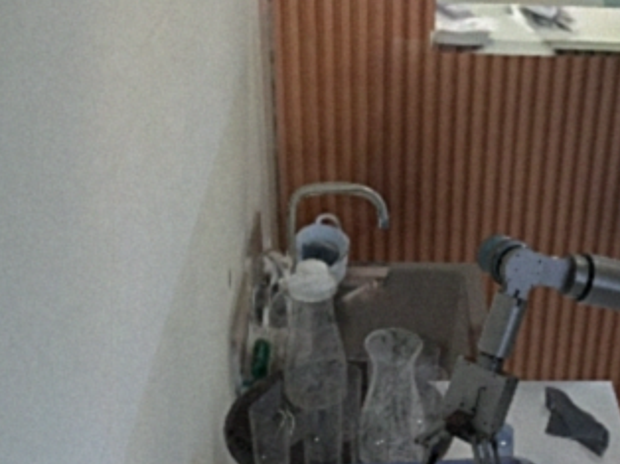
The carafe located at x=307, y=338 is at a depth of one hundred eighty-eight centimetres.
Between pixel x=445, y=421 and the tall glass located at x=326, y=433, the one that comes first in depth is pixel x=445, y=421.
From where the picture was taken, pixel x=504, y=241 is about one hundred fifty-one centimetres away.
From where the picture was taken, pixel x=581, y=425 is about one hundred eighty-five centimetres away.
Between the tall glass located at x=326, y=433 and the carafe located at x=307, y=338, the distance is nineteen centimetres.
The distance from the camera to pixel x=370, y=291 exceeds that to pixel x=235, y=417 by sixty-four centimetres.
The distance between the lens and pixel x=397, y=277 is two hundred fifty-four centimetres.
